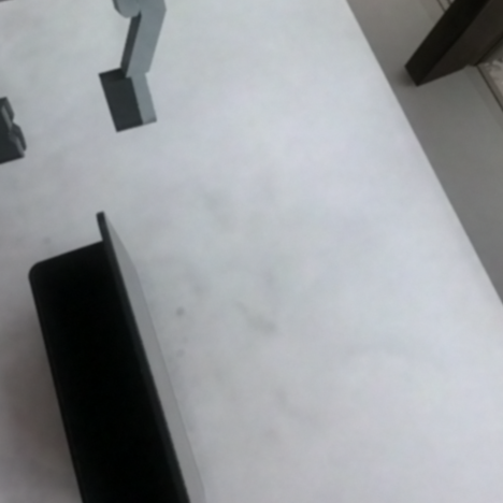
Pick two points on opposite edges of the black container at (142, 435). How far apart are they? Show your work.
Real span ≈ 5.0 cm
Opposite edges: (63, 425), (175, 397)
Span in the image = sqrt((175 - 63)^2 + (425 - 397)^2) = 115 px
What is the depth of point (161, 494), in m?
0.233
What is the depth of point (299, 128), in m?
0.310
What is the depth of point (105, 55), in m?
0.318
